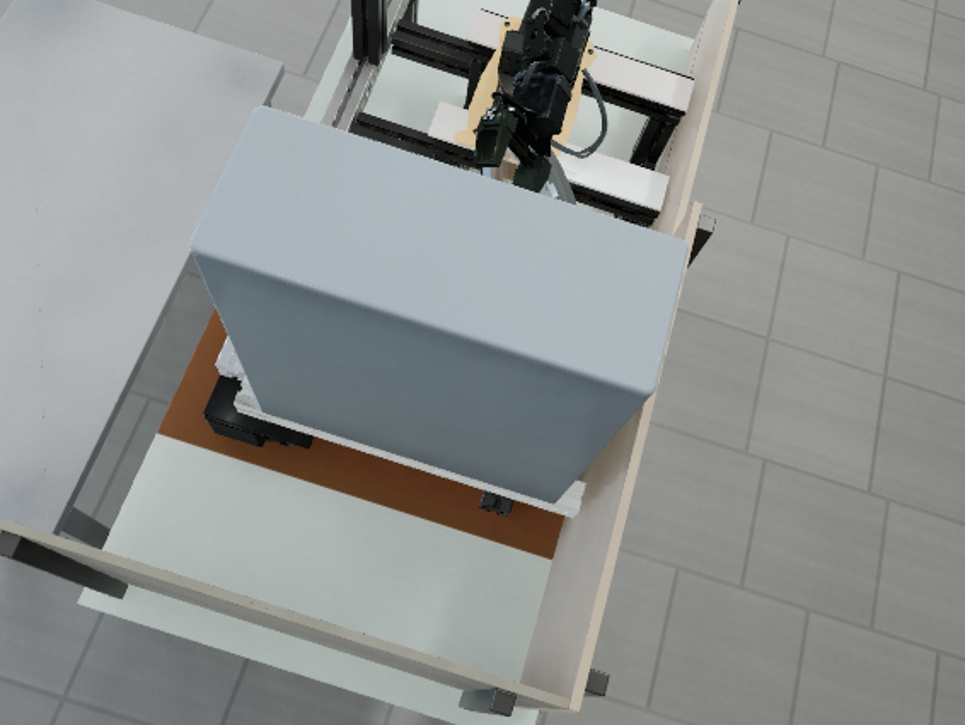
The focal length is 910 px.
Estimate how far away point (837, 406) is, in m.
2.211
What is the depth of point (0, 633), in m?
1.795
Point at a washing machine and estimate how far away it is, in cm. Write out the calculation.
Position in the image: (456, 292)
Endpoints: (192, 236), (656, 385)
Span in pixels = sqrt((656 - 192)^2 + (385 - 236)^2) = 487 px
True span: about 37.5 cm
Depth = focal length * true span / span in pixels = 910 * 37.5 / 487 = 70.1 cm
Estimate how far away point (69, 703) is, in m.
1.767
